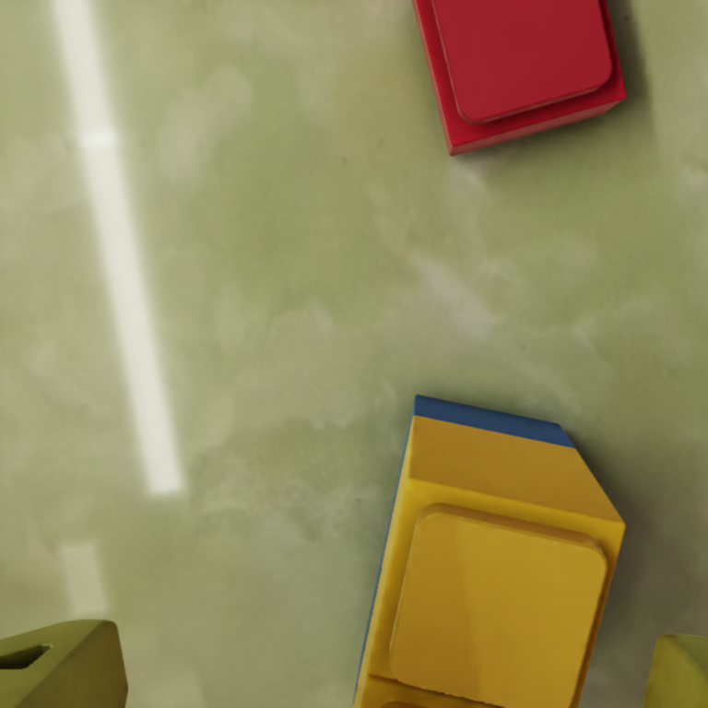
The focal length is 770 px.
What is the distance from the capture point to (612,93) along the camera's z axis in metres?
0.136

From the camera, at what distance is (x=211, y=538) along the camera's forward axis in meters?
0.178

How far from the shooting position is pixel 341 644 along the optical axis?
179mm

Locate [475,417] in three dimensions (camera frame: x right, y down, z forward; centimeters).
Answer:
(2.5, 1.3, 15.6)

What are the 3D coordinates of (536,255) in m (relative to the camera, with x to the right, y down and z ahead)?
(0.038, -0.020, 0.161)

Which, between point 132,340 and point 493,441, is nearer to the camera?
point 493,441

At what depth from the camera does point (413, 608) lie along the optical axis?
109 mm

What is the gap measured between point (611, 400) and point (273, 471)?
7.6 centimetres

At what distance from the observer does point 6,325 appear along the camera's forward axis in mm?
175

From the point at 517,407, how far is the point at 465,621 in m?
0.066

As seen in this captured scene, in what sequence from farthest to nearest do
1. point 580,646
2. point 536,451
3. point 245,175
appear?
point 245,175
point 536,451
point 580,646

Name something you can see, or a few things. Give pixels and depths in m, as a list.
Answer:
- yellow-orange toy brick (496,522): 0.107 m

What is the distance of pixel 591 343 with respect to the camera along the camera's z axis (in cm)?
16.2

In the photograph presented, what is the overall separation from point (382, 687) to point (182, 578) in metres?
0.078

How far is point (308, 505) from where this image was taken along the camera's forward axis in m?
0.174

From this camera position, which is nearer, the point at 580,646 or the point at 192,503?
the point at 580,646

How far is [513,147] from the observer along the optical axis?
158 mm

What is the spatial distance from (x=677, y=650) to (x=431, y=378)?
89 mm
